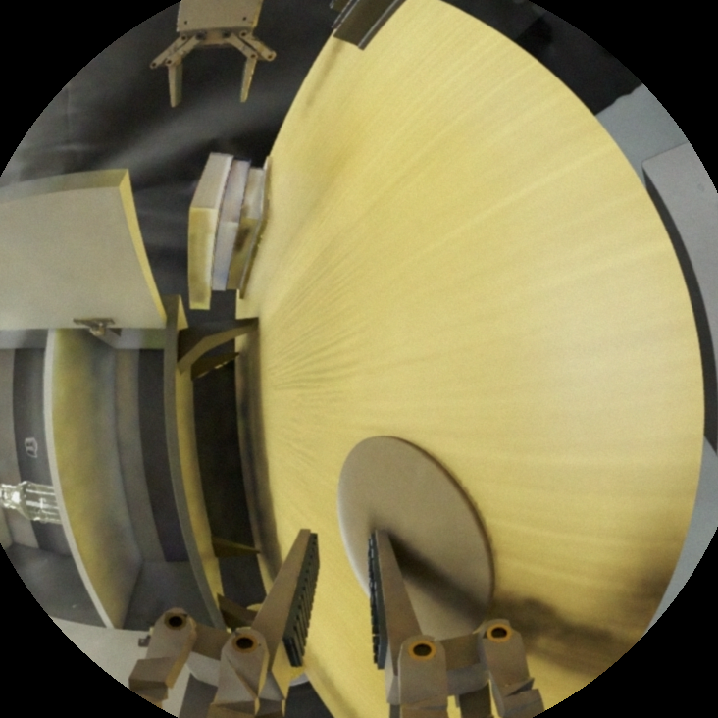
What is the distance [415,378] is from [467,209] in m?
0.058

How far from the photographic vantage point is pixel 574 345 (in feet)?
0.154

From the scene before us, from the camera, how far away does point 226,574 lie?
1.893ft

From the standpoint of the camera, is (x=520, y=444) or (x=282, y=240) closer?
(x=520, y=444)

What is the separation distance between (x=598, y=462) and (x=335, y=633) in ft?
0.842

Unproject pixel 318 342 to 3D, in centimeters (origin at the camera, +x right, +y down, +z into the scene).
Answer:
(-2.5, -1.0, 16.9)

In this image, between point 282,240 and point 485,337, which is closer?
point 485,337

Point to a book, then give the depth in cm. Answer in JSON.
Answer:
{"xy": [207, 210], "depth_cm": 28.4}

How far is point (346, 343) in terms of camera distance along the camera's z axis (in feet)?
0.448

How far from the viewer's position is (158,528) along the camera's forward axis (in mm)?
412

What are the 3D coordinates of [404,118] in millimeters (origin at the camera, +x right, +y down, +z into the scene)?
(21, -111, 91)

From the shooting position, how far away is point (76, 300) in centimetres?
16.3

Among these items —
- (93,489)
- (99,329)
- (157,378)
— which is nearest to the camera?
(99,329)

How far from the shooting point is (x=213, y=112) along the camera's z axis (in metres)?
0.475

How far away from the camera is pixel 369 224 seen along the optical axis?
11.9 cm

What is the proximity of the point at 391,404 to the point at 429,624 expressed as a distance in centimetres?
9.4

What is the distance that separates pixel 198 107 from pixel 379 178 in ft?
2.797

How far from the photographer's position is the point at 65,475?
0.189m
